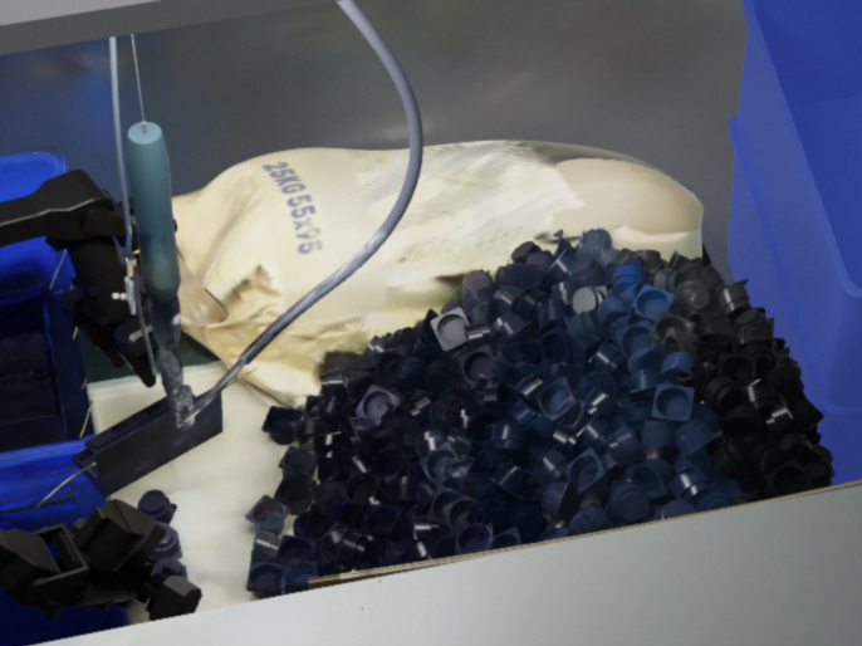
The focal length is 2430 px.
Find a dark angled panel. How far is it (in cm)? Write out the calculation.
Pixel: (147, 446)
Endpoints: (86, 477), (222, 410)
Span in pixels = √((222 − 86)² + (477 − 410)²) = 152 px
True span ≈ 18.7 cm
Distance from the camera = focal length × true span / span in pixels = 2430 × 18.7 / 152 = 299.0 cm
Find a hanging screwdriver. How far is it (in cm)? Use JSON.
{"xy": [143, 174], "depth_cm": 247.8}
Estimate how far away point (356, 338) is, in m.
3.070
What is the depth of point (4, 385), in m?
3.382
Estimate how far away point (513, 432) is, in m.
2.799
